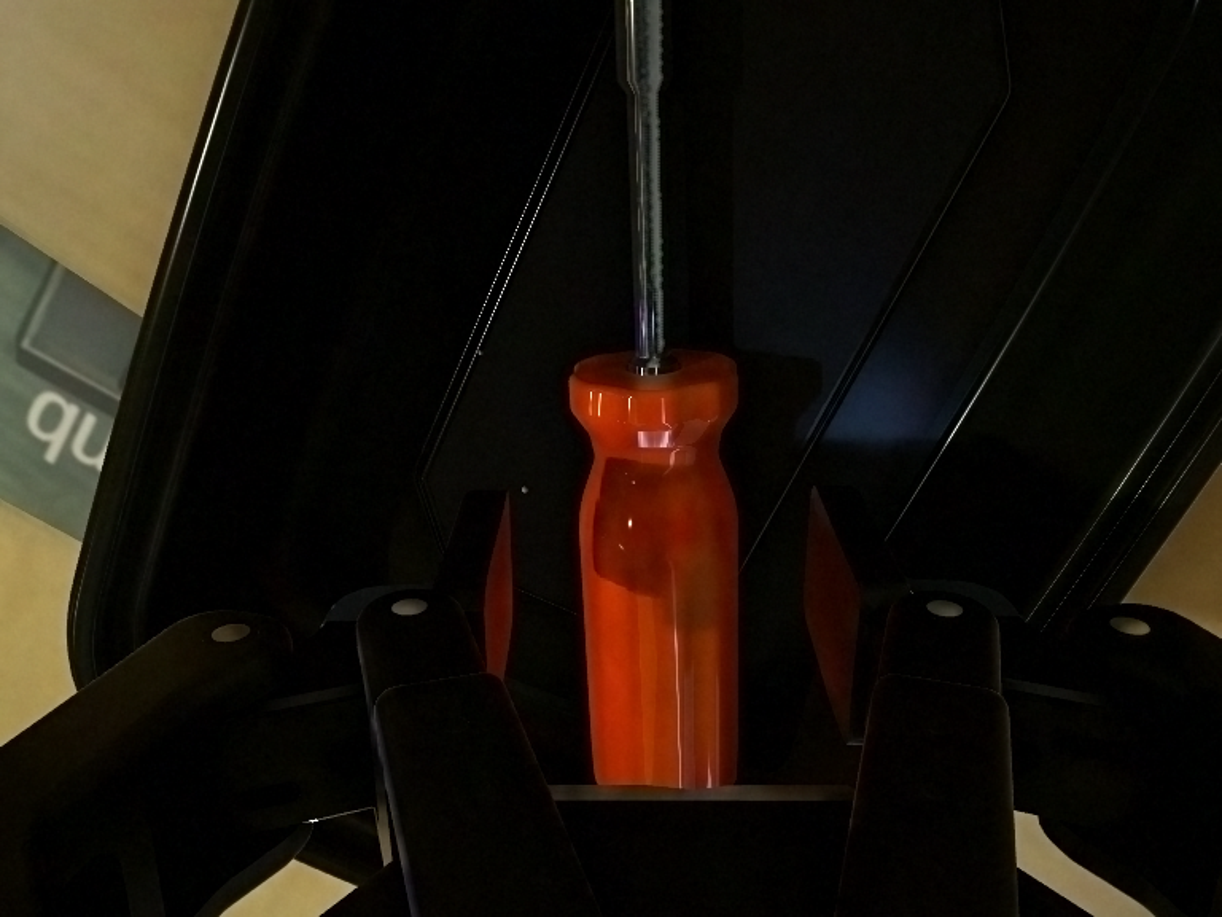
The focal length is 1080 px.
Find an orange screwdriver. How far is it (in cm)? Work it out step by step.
Pixel: (649, 545)
Opposite edges: (569, 394), (737, 394)
Size in pixels = 737 − 569 = 168 px
Physical size ≈ 2.8 cm
Depth = focal length × physical size ÷ size in pixels = 1080 × 2.8 ÷ 168 = 18.0 cm
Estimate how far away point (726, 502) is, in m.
0.185
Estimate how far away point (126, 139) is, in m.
0.189
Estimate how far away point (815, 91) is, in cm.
17.8
